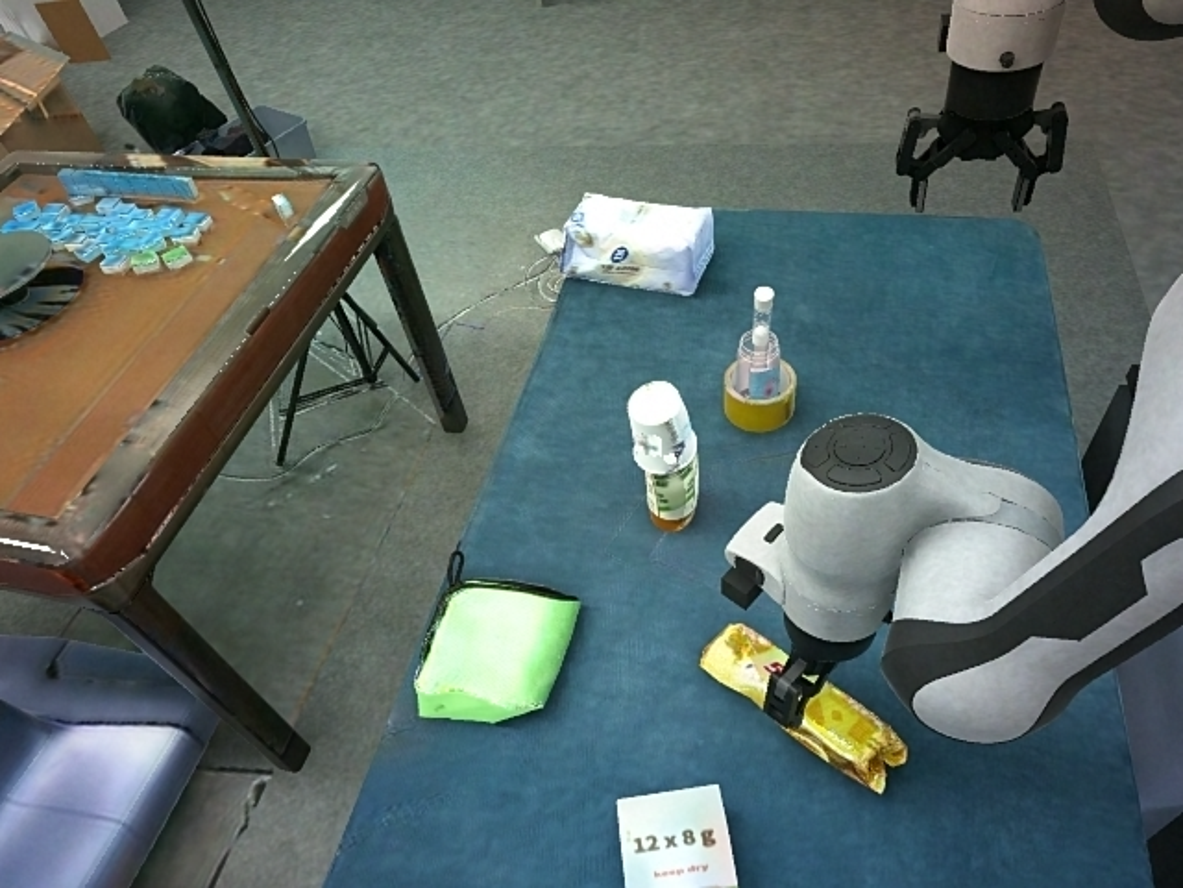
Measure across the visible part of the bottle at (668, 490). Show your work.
Actual size ≈ 5.9 cm
Endpoints: (646, 490), (698, 490)
Size in pixels = 698 - 646 = 52 px
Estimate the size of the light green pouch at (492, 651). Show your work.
Actual size ≈ 16.2 cm
Endpoints: (471, 719), (515, 581)
Size in pixels = sqrt((515 - 471)^2 + (719 - 581)^2) = 145 px
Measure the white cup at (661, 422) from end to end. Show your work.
Actual size ≈ 10.2 cm
Endpoints: (655, 381), (669, 473)
Size in pixels = sqrt((669 - 655)^2 + (473 - 381)^2) = 93 px
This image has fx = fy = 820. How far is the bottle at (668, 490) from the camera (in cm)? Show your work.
Distance from the camera = focal length * actual size / size in pixels = 820 * 5.9 / 52 = 93.0 cm
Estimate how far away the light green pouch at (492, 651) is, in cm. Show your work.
Distance from the camera = focal length * actual size / size in pixels = 820 * 16.2 / 145 = 91.6 cm
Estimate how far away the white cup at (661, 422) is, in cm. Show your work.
Distance from the camera = focal length * actual size / size in pixels = 820 * 10.2 / 93 = 89.9 cm
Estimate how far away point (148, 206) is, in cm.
172.5
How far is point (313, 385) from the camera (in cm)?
242.5
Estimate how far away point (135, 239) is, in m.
1.60
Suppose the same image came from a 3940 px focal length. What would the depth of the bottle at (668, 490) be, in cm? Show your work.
Distance from the camera = focal length * actual size / size in pixels = 3940 * 5.9 / 52 = 447.0 cm
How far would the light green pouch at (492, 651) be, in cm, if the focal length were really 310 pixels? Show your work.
Distance from the camera = focal length * actual size / size in pixels = 310 * 16.2 / 145 = 34.6 cm
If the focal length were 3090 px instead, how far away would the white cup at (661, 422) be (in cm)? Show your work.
Distance from the camera = focal length * actual size / size in pixels = 3090 * 10.2 / 93 = 338.9 cm
